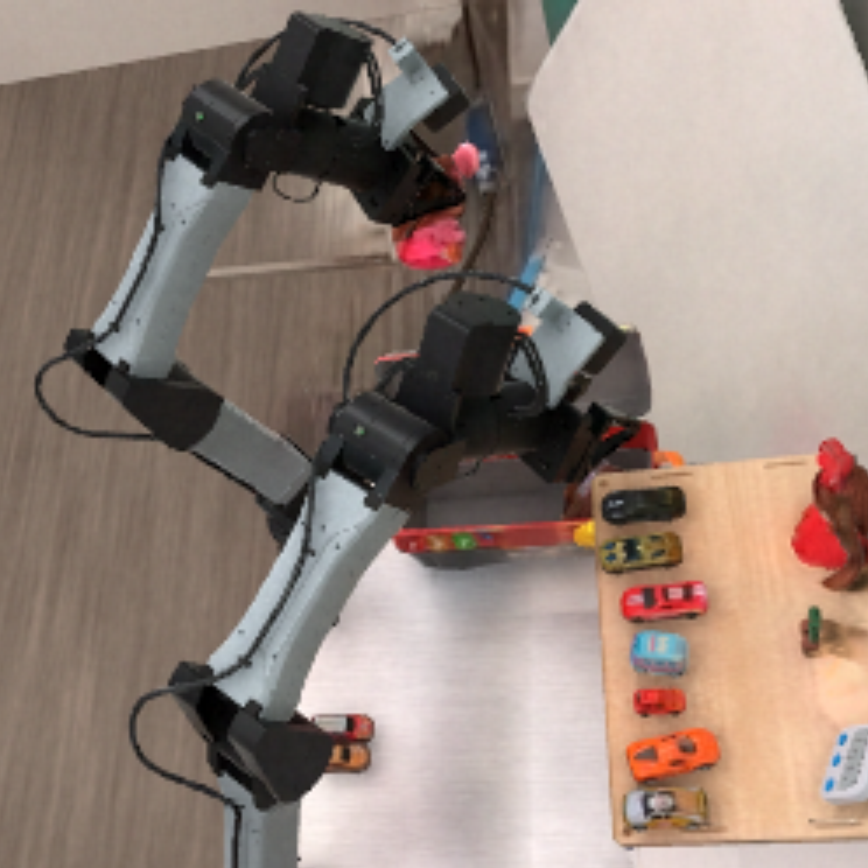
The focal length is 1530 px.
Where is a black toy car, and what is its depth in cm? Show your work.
Pixel: (666, 502)
Opposite edges: (602, 505), (685, 505)
Size in pixels = 685 - 602 = 83 px
True size ~ 6.8 cm
Depth = focal length * true size / size in pixels = 1530 * 6.8 / 83 = 125.3 cm
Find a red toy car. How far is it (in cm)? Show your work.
Pixel: (670, 596)
Opposite edges: (619, 606), (706, 598)
Size in pixels = sqrt((706 - 619)**2 + (606 - 598)**2) = 87 px
True size ~ 6.8 cm
Depth = focal length * true size / size in pixels = 1530 * 6.8 / 87 = 119.6 cm
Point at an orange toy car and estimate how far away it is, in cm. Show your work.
Pixel: (691, 757)
Opposite edges: (630, 765), (716, 743)
Size in pixels = sqrt((716 - 630)**2 + (765 - 743)**2) = 89 px
True size ~ 6.8 cm
Depth = focal length * true size / size in pixels = 1530 * 6.8 / 89 = 116.9 cm
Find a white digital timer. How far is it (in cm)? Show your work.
Pixel: (859, 764)
Opposite edges: (845, 804), (865, 725)
Size in pixels = sqrt((865 - 845)**2 + (804 - 725)**2) = 81 px
True size ~ 6.2 cm
Depth = focal length * true size / size in pixels = 1530 * 6.2 / 81 = 117.1 cm
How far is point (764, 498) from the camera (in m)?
1.272
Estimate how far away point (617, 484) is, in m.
1.320
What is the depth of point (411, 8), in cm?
301.2
